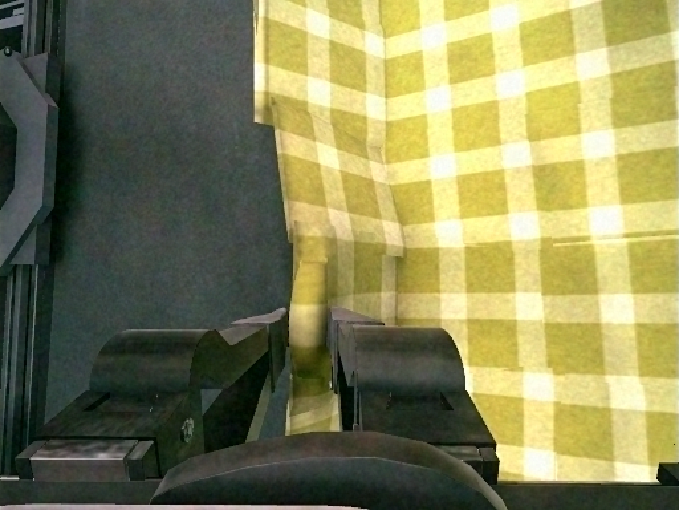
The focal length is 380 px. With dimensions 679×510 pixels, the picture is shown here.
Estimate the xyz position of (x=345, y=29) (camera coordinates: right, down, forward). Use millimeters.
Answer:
(4, -134, 226)

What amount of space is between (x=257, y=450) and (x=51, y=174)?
375mm

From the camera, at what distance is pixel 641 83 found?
0.629ft

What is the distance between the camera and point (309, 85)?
21.1cm

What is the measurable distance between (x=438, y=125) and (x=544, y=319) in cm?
12.5

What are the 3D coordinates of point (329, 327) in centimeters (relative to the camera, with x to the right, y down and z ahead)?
(-0.4, 2.6, 13.8)

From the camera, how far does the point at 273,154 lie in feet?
0.90

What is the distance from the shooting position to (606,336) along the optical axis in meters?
0.19

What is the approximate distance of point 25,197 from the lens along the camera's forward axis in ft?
1.05

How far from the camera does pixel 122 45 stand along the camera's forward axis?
13.18 inches

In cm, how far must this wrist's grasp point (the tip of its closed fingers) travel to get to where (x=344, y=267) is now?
3.5

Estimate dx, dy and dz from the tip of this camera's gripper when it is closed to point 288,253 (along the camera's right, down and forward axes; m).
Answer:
(-0.025, -0.029, 0.115)

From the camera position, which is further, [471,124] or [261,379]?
[471,124]

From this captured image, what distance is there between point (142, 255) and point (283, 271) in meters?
0.13

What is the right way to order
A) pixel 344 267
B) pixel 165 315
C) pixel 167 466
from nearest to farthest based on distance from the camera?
pixel 167 466 < pixel 344 267 < pixel 165 315

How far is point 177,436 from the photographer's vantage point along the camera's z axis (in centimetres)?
6.5

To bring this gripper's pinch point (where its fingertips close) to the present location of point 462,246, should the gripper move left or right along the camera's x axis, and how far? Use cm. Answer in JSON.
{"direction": "right", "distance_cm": 8.0}

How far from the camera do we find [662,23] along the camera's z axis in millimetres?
190

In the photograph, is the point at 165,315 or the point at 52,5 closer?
the point at 165,315

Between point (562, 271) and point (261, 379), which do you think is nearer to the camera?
point (261, 379)

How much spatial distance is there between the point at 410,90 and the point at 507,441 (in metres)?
0.21

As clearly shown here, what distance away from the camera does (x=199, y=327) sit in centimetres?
28.8

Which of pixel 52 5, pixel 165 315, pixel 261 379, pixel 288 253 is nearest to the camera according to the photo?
pixel 261 379

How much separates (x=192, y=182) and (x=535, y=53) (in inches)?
9.71

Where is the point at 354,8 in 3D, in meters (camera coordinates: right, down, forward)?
(0.009, -0.150, 0.231)

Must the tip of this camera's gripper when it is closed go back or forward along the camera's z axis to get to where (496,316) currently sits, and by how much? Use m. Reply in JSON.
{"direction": "forward", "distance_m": 0.058}

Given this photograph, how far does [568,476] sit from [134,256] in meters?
0.33
